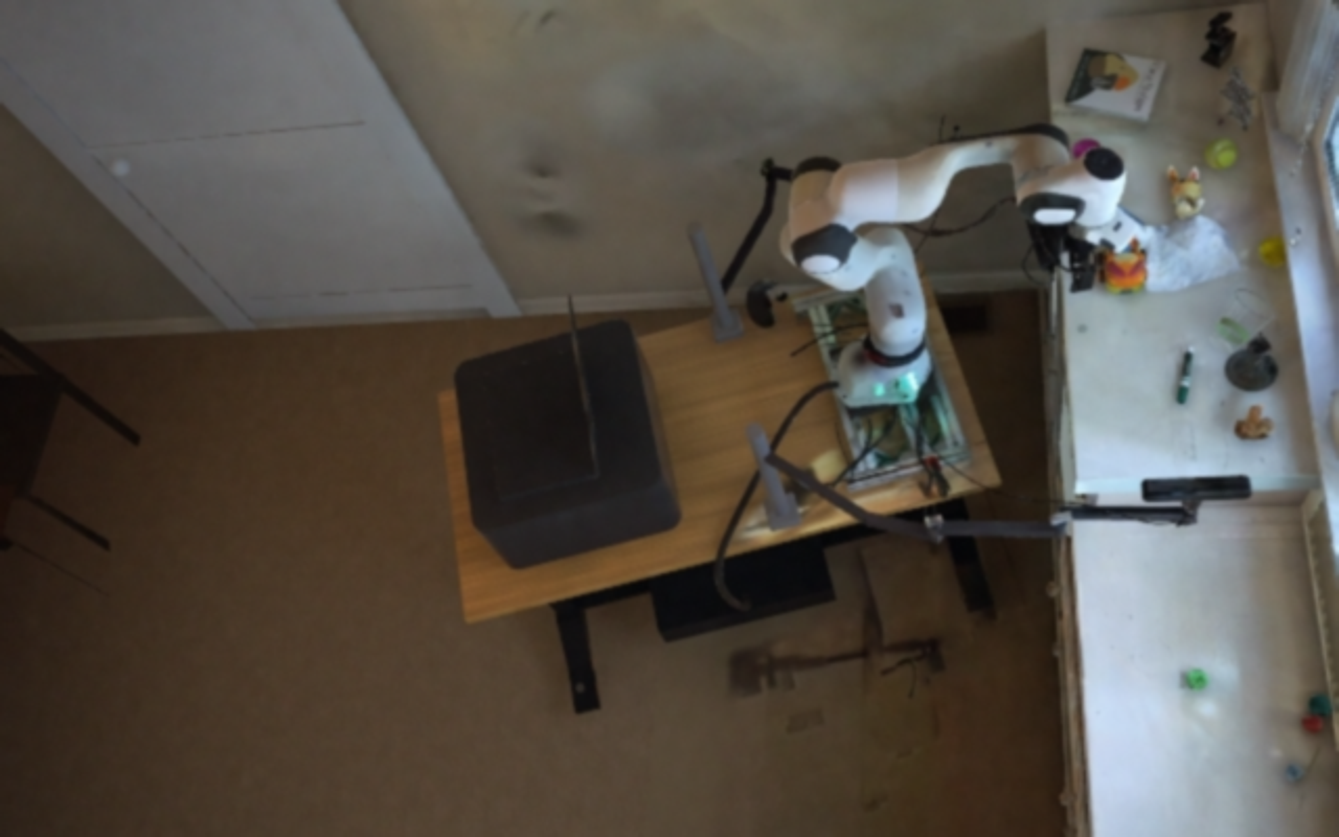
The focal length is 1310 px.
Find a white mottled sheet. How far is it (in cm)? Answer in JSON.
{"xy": [1191, 262], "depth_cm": 269.4}
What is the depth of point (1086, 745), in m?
2.526
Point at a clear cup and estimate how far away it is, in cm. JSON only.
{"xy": [1243, 304], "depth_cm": 255.6}
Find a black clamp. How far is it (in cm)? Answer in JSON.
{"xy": [1222, 47], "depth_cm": 284.2}
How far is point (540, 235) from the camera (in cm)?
397.2
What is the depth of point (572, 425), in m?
2.827
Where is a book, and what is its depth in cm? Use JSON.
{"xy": [1095, 70], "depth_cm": 295.6}
